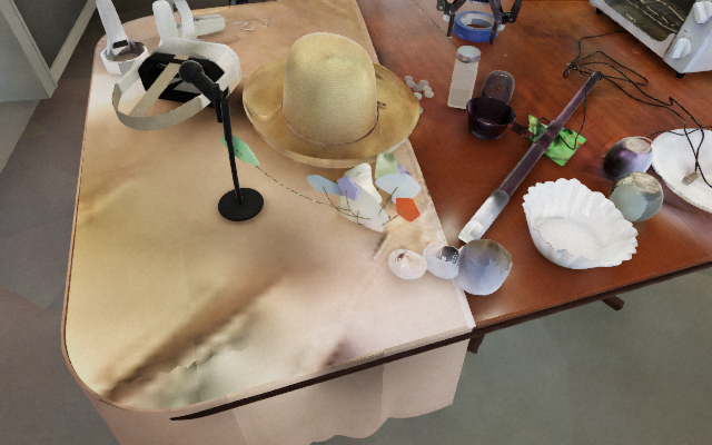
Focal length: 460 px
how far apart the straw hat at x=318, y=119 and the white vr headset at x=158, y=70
36.1 centimeters
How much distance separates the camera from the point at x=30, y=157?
196.5 centimeters
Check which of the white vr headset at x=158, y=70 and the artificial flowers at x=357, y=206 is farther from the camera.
the white vr headset
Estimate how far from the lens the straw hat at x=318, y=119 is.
75.6 centimeters
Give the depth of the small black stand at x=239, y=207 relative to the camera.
69.8 centimeters
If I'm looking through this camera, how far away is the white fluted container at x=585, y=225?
69.1 centimeters
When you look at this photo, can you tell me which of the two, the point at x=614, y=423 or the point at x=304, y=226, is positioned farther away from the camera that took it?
the point at x=614, y=423
